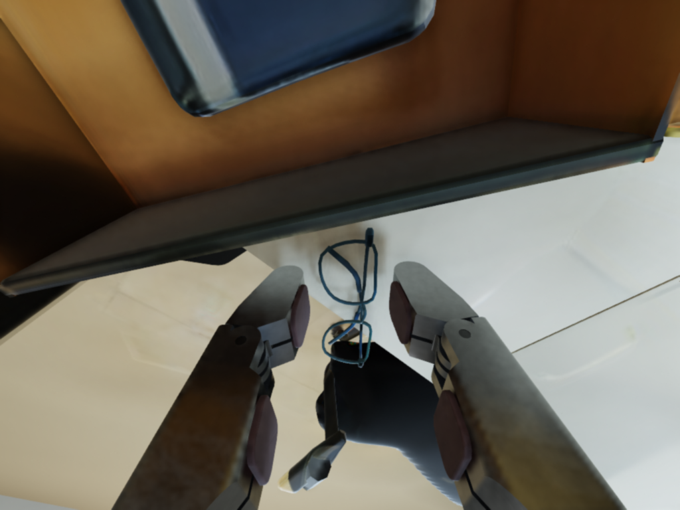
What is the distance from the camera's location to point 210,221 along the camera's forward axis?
3.97 inches

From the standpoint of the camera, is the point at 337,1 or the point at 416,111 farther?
the point at 416,111

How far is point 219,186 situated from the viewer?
6.12 inches

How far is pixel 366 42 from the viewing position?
3.96 inches

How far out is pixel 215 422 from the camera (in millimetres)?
84

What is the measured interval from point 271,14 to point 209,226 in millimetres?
84

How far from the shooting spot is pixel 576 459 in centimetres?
7.2

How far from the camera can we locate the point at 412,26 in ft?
0.32

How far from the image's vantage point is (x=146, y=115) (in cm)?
13.5

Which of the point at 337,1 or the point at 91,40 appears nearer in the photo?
the point at 337,1

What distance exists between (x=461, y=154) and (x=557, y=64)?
0.05 metres

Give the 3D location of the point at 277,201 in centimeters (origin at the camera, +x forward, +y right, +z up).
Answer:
(10.2, -2.5, 2.2)

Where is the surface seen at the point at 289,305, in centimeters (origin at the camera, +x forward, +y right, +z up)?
(13.2, -2.7, -2.6)

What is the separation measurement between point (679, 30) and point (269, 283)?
0.17 meters

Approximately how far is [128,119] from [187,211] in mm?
65

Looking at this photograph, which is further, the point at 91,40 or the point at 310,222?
the point at 91,40

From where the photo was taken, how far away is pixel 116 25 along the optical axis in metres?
0.12

